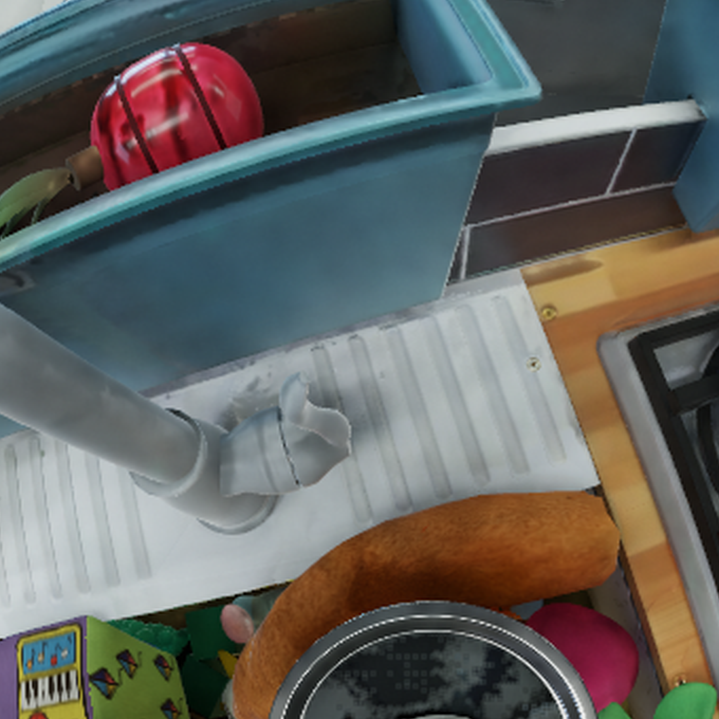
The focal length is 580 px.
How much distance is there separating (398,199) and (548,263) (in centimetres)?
16.3

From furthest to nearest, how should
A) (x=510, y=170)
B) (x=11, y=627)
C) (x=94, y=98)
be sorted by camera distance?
1. (x=11, y=627)
2. (x=510, y=170)
3. (x=94, y=98)

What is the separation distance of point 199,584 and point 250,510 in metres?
0.048

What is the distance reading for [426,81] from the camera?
0.538ft

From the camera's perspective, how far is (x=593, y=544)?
22.3 centimetres

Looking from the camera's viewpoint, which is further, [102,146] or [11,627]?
[11,627]

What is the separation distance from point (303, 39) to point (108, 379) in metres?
0.124

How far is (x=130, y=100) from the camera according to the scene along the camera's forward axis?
13.2 centimetres

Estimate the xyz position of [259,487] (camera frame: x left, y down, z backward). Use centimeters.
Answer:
(3.7, 4.6, -20.6)

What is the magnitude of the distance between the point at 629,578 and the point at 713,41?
0.758 ft

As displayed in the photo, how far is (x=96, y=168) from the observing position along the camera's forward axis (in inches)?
5.45

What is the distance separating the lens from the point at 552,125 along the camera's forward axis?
19.3 centimetres

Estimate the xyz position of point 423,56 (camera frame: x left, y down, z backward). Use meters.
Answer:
(-0.017, -0.092, -0.159)

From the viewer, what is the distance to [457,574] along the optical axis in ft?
0.746

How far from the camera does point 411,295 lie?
0.213m

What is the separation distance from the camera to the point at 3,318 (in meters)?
0.099

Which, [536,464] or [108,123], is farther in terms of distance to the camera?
[536,464]
